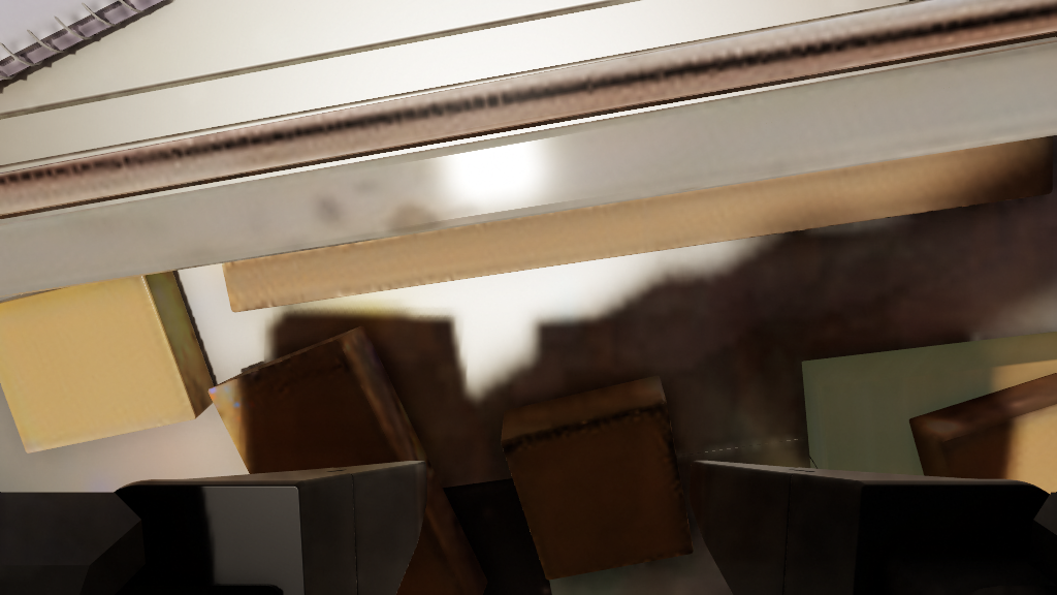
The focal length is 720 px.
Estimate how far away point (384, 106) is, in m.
0.153
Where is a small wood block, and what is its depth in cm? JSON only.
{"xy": [632, 504], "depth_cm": 20.1}
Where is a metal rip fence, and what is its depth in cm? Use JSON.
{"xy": [919, 119], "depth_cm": 14.4}
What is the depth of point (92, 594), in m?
0.078
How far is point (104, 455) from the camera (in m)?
0.222
